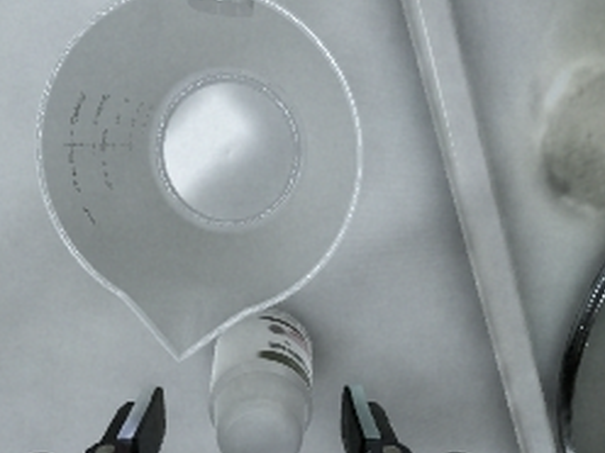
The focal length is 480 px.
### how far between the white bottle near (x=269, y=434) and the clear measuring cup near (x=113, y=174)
10.3 cm.

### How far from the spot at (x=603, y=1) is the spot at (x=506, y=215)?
8.2 cm.

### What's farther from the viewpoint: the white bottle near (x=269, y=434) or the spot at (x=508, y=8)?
The spot at (x=508, y=8).

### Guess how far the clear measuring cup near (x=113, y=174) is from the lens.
16.4 cm.

